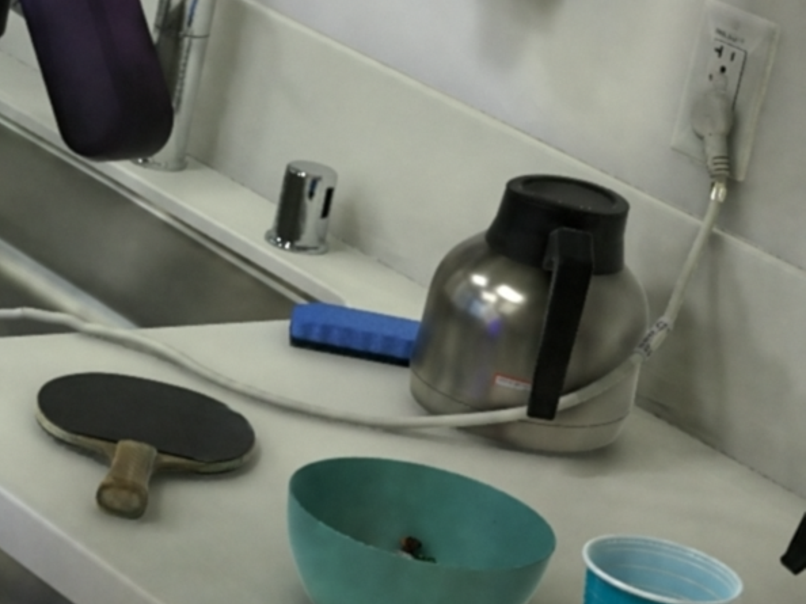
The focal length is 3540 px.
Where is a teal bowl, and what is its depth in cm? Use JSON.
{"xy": [357, 563], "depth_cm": 213.1}
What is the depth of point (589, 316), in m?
2.52
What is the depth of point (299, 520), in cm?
216.5
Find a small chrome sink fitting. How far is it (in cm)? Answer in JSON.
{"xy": [301, 186], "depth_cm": 288.2}
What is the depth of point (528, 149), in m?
2.77
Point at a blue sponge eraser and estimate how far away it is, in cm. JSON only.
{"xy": [330, 326], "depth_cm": 266.0}
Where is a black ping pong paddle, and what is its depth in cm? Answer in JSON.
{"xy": [217, 440], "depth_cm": 241.2}
